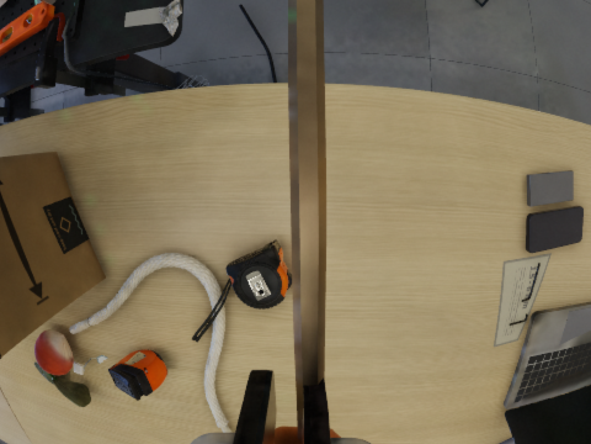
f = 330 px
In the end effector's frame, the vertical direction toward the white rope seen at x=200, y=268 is down.
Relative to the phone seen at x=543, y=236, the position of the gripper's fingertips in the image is lower.
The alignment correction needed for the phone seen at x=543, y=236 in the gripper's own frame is 13.6 in right and 1.0 in down.
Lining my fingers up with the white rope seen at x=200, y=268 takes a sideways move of 5.0 in left.
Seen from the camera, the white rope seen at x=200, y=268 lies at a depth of 15.8 in.
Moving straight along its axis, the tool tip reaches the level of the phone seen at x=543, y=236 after 11.1 in.
